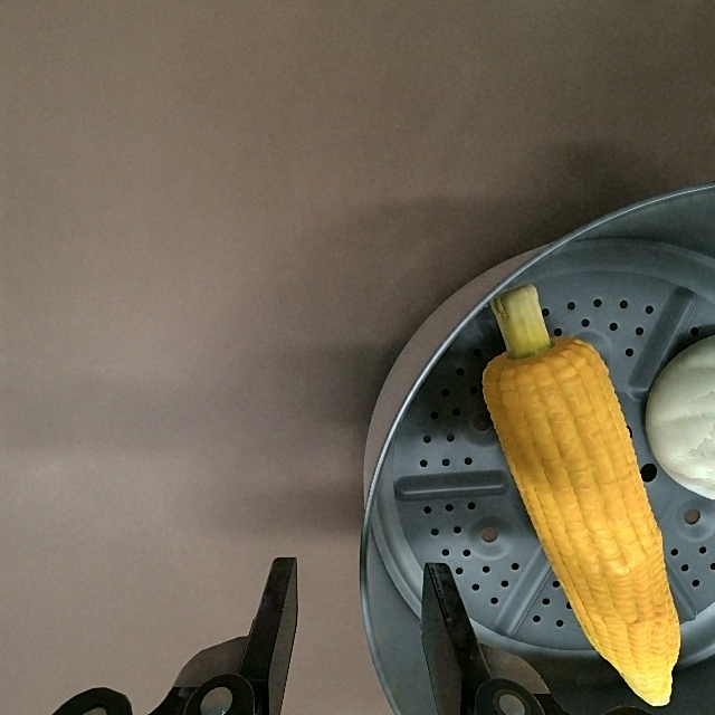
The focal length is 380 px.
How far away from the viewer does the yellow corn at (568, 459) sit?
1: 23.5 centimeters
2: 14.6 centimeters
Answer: 2: 14.6 centimeters
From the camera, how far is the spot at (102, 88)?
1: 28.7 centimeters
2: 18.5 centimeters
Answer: 2: 18.5 centimeters
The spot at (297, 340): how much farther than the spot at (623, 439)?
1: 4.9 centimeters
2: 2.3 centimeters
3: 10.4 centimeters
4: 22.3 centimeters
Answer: 1: 4.9 centimeters
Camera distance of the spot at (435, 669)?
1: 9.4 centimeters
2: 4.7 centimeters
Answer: 1: 9.4 centimeters
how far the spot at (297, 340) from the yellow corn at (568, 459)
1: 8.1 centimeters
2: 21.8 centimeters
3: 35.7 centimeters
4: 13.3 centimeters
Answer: 4: 13.3 centimeters
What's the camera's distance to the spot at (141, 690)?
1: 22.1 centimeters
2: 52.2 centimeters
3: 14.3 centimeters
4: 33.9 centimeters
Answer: 1: 22.1 centimeters
